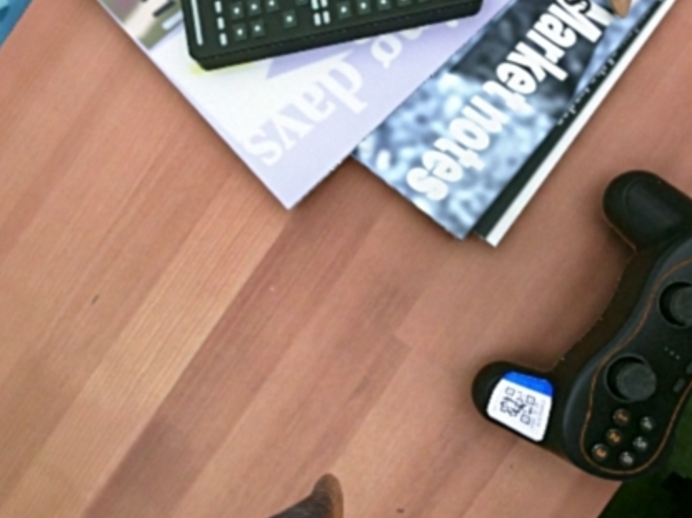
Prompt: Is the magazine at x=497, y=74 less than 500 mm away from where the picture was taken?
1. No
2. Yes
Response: 2

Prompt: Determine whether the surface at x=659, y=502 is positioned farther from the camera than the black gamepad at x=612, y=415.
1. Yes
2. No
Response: 1

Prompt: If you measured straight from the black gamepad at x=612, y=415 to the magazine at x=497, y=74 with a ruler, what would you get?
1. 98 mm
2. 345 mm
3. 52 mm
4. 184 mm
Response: 4

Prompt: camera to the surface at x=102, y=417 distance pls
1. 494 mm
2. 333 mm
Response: 2

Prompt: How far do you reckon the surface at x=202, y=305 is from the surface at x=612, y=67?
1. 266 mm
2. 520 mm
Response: 1

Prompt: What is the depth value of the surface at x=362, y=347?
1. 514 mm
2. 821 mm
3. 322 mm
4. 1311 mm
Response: 3

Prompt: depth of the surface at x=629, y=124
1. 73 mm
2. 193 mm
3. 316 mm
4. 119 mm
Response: 3

